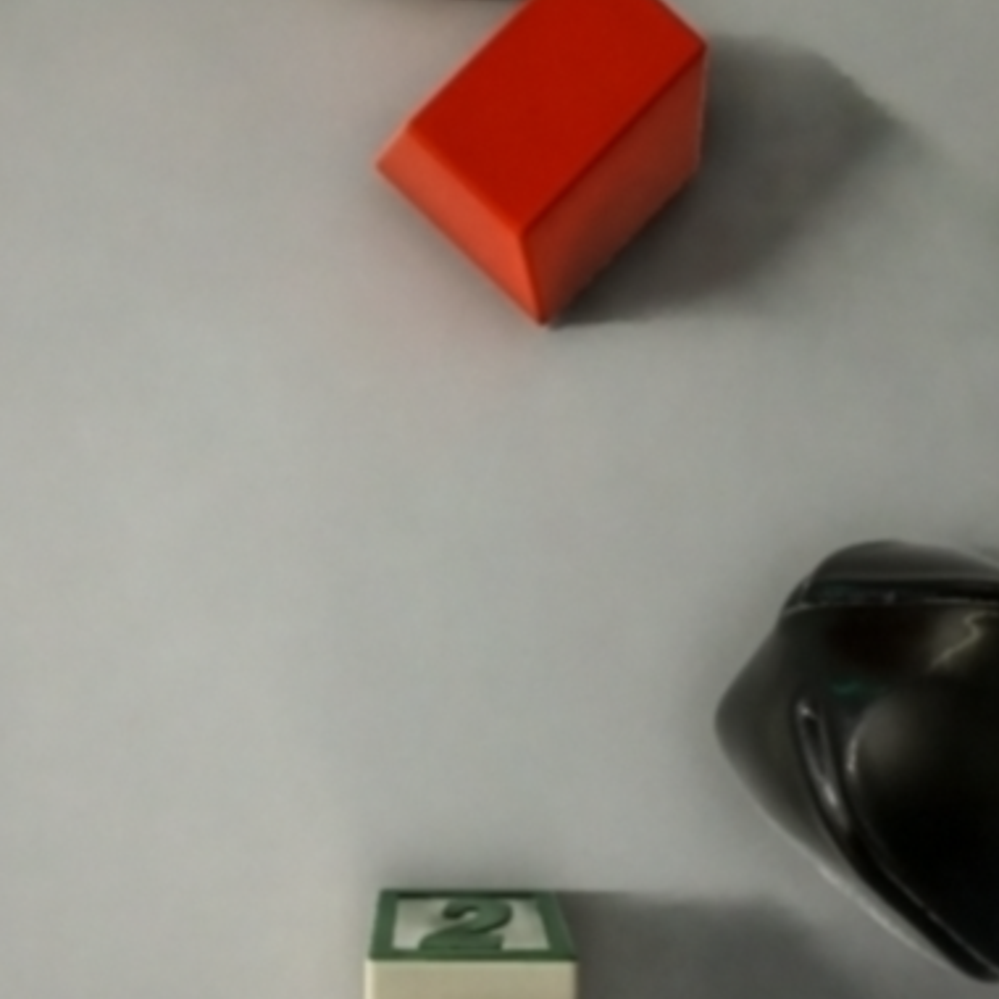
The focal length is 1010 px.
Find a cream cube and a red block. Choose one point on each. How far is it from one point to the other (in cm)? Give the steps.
Cream cube: at (448, 997), depth ≈ 13.9 cm
Red block: at (577, 156), depth ≈ 14.3 cm
Gap across the image ≈ 11.9 cm
Depth gap = 14.3 - 13.9 = 0.4 cm
Distance = sqrt(gap across the image^2 + depth gap^2) = sqrt(11.9^2 + 0.4^2) = 11.9 cm
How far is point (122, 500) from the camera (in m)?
0.17
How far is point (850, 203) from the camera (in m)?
0.18
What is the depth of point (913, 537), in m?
0.17
